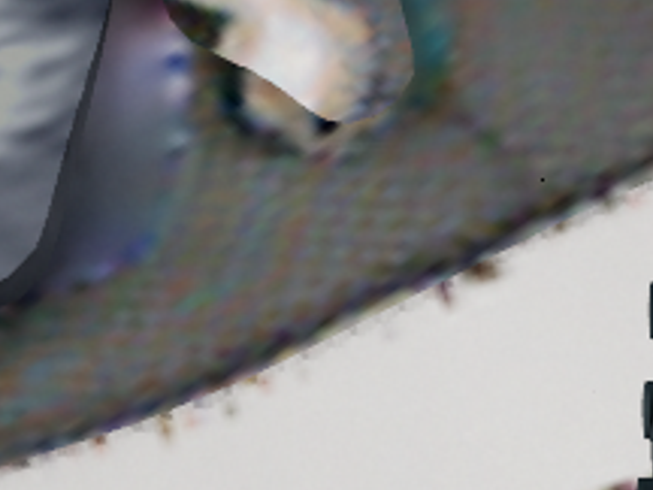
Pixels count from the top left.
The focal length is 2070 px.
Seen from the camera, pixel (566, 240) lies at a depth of 12.2 in.
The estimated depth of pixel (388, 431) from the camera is 11.9 in.
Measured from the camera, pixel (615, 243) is 12.2 in away.
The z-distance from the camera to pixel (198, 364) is 12.1 in.
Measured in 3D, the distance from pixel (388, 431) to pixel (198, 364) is 1.2 in.
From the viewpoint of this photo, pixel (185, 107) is 12.6 in away.
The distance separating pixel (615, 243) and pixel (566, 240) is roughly 0.3 in.
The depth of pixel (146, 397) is 12.0 in.
